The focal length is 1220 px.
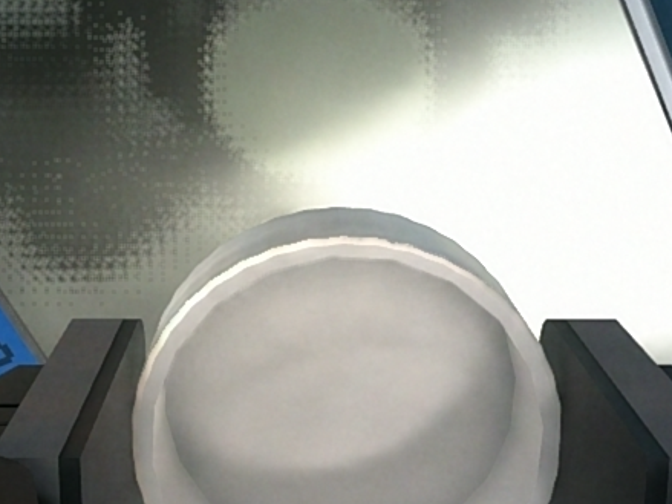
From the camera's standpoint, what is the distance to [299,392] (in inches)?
5.07

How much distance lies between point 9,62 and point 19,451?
88 mm

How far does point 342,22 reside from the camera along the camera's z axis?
0.163m

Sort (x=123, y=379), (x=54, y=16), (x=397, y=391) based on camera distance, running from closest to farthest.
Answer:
(x=123, y=379) → (x=397, y=391) → (x=54, y=16)

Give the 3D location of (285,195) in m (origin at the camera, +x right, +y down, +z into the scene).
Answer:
(-0.007, -0.008, 0.174)

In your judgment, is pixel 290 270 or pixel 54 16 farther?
pixel 54 16

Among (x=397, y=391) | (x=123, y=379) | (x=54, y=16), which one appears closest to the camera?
(x=123, y=379)

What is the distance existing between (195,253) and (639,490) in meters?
0.098

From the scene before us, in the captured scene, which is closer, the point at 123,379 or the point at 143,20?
the point at 123,379

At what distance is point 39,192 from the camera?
172 millimetres

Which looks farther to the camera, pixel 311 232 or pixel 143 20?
pixel 143 20

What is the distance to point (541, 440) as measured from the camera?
11.7 cm

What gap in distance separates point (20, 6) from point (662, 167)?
0.299 ft

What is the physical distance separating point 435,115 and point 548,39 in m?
0.018

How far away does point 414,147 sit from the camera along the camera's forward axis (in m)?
0.171

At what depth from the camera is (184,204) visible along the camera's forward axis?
17.4cm

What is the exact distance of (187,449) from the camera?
13.0cm

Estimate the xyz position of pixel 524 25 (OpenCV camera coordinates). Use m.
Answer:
(0.025, -0.030, 0.164)

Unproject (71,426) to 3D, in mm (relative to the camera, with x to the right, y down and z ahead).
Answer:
(-20, 13, 93)

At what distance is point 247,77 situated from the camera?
0.166m

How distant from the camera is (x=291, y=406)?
129 millimetres

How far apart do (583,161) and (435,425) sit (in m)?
0.058
